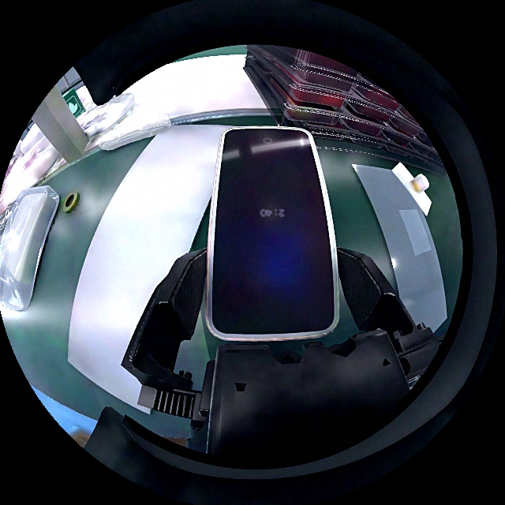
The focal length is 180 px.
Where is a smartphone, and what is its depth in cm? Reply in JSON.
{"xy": [263, 259], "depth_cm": 9.8}
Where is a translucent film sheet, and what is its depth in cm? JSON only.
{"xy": [410, 247], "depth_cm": 15.4}
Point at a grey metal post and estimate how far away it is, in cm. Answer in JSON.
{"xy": [77, 151], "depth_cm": 15.6}
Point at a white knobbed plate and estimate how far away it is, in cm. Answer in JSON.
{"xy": [417, 186], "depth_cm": 17.6}
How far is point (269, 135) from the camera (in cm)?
12.0
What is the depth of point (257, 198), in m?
0.106
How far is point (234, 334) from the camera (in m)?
0.089
